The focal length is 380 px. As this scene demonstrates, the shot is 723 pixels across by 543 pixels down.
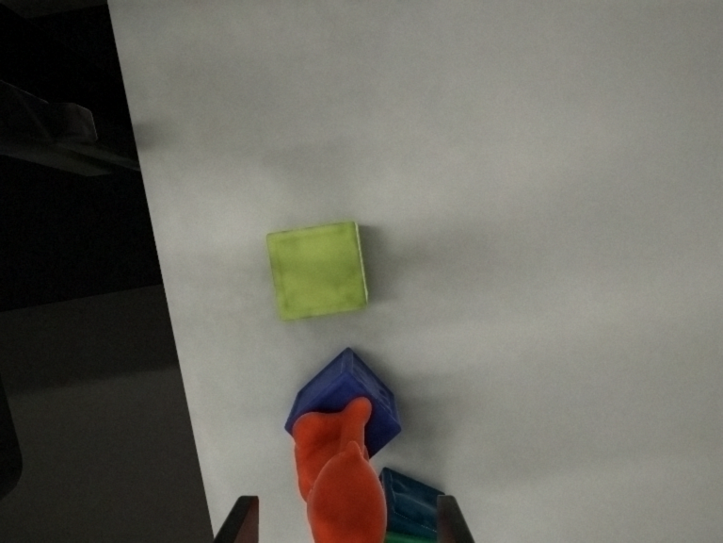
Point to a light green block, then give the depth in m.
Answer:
(327, 254), 0.232 m

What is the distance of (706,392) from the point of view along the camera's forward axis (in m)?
0.296

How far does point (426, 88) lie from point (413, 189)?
0.235 feet

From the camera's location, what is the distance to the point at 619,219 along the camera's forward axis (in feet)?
0.932

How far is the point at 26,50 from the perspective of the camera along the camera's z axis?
0.379 metres

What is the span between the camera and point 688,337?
11.49 inches

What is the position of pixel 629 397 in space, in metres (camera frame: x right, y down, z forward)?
(0.206, 0.097, 0.296)

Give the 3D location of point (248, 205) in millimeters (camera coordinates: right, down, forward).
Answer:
(-84, -48, 284)

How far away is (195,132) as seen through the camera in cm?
27.9

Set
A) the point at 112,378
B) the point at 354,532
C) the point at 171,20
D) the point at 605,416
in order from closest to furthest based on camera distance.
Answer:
the point at 354,532 → the point at 171,20 → the point at 605,416 → the point at 112,378

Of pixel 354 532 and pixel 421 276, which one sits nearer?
pixel 354 532

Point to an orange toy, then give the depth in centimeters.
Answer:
[356, 493], 17.1 centimeters

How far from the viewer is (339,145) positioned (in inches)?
11.01

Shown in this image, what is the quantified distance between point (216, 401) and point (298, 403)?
75 mm

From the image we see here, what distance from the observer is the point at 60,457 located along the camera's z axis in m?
0.944

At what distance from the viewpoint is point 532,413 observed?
29.7cm

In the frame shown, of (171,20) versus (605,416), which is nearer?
(171,20)

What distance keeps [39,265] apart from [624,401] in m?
0.886

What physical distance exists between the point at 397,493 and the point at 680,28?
386mm
